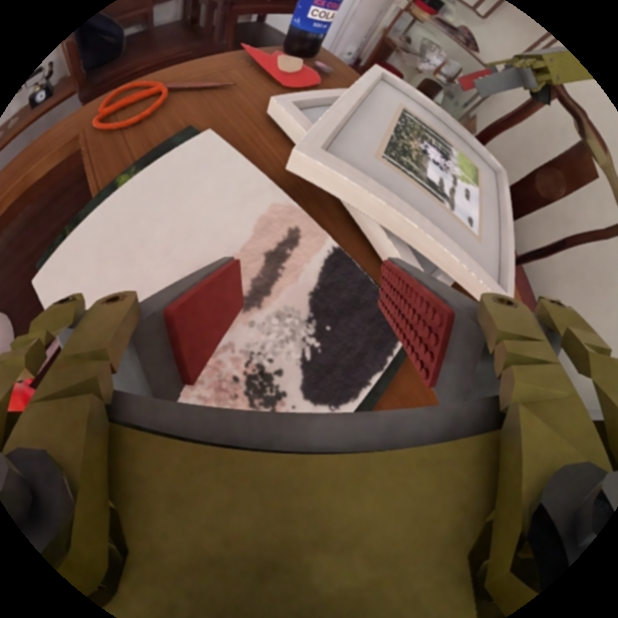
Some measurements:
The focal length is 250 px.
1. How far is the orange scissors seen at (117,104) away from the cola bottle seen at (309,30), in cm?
28.2 centimetres.
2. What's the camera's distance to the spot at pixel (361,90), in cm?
19.4 centimetres.
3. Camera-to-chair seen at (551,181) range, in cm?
34.5 centimetres.
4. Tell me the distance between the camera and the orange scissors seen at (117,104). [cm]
16.0 centimetres.
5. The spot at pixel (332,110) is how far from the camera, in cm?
17.4 centimetres.
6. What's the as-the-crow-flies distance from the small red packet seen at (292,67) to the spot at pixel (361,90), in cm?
13.0 centimetres.
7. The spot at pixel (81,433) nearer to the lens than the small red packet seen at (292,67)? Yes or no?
Yes.
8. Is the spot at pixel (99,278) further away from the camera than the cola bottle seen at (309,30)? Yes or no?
No.
